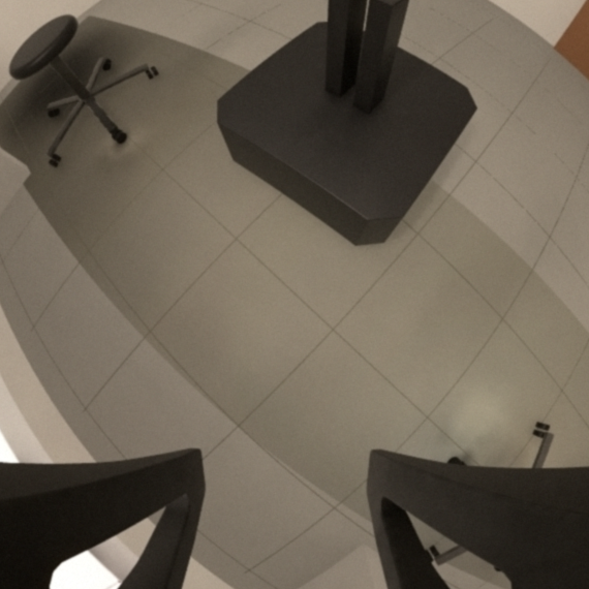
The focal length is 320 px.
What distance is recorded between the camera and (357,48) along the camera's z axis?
0.612 m

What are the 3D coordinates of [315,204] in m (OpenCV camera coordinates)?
(0.057, -0.243, 0.839)

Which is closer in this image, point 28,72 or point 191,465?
point 191,465

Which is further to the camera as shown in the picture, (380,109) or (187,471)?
(380,109)

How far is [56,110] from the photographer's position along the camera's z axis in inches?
42.50

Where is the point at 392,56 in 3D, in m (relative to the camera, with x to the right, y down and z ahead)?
(0.229, -0.548, 0.574)

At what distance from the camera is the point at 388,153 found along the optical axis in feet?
2.383

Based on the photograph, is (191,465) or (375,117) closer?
(191,465)

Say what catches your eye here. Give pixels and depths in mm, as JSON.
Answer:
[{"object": "stool", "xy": [51, 45], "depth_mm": 603}]

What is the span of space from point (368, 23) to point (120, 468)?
73.6 cm

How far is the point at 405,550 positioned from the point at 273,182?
94.6 cm

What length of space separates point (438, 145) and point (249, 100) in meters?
0.528

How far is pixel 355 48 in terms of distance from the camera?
23.97 inches

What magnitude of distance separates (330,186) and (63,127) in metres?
1.185

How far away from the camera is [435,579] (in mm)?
43

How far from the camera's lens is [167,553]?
0.161ft

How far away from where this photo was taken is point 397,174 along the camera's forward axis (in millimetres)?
717

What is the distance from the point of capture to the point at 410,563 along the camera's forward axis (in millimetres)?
47
